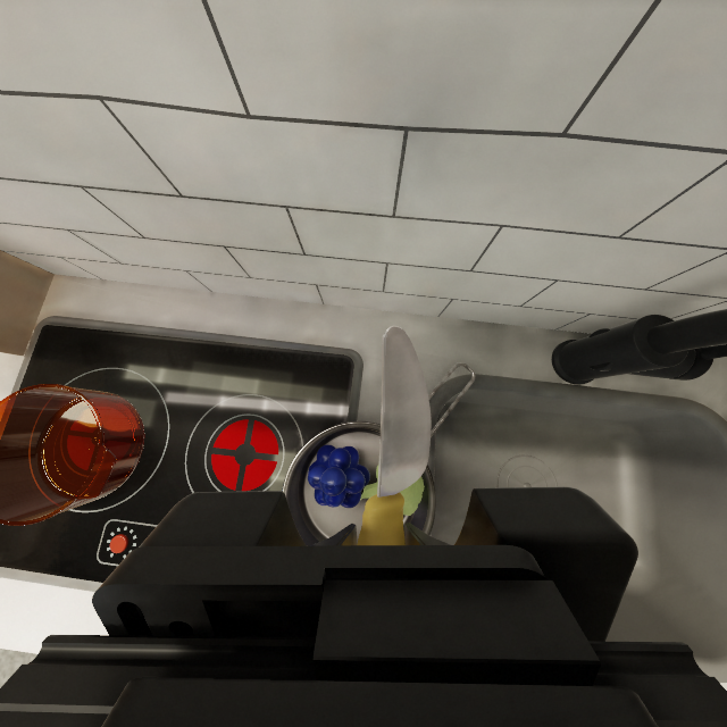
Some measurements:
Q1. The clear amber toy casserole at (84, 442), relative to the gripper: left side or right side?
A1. left

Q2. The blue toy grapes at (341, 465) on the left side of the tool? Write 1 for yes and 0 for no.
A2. 1

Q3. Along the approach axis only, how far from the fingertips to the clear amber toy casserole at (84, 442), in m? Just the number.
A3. 0.06

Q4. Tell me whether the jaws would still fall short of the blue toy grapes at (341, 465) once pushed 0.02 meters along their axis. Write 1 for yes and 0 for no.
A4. 1

